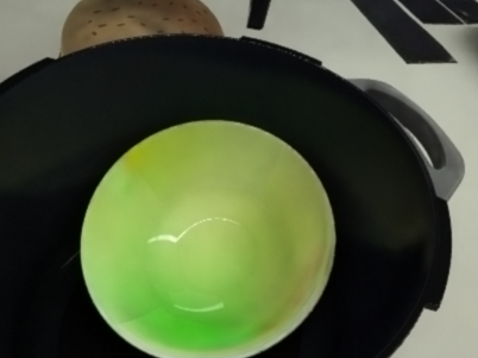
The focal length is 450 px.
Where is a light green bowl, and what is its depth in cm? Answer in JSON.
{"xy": [205, 198], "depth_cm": 18.3}
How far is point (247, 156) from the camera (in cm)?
17.5
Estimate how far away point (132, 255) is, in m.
0.162
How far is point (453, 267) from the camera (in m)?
0.202
